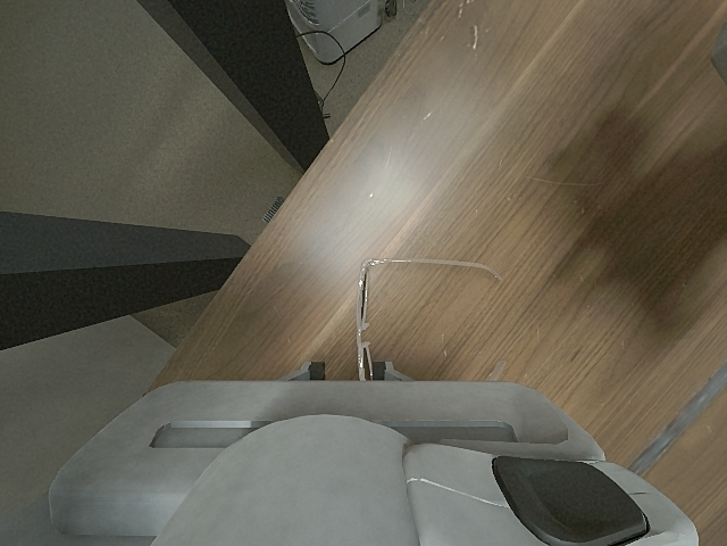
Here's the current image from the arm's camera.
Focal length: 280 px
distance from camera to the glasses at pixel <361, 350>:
25 centimetres.
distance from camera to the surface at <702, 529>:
30 centimetres.
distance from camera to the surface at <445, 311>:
29 centimetres.
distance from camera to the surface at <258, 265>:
28 centimetres.
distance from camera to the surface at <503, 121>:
27 centimetres.
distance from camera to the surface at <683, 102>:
26 centimetres.
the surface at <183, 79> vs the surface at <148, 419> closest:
The surface at <148, 419>.
